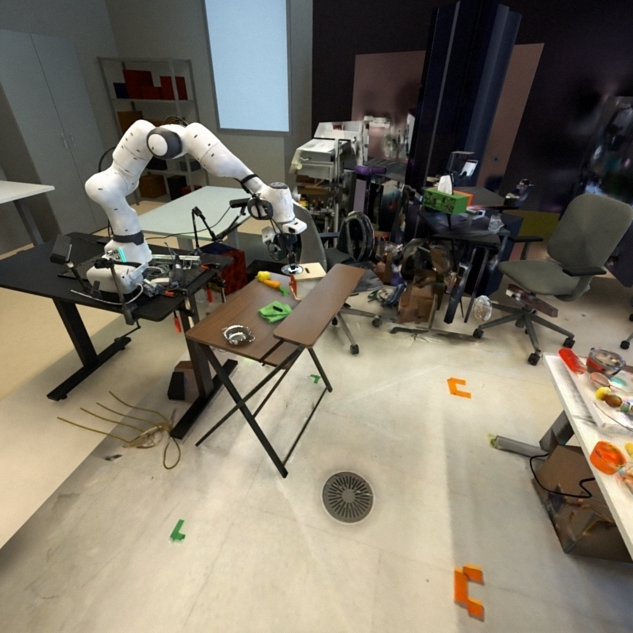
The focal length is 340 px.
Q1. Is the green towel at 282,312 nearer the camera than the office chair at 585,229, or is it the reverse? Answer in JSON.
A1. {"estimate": "green towel"}

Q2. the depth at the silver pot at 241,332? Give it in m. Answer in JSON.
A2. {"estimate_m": 1.36}

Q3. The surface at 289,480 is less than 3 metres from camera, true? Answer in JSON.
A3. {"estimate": true}

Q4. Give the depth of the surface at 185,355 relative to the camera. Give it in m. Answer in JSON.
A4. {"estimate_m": 2.32}

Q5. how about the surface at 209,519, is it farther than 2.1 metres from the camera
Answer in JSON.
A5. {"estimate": false}

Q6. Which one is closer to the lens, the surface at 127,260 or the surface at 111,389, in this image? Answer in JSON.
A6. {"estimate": "surface at 127,260"}

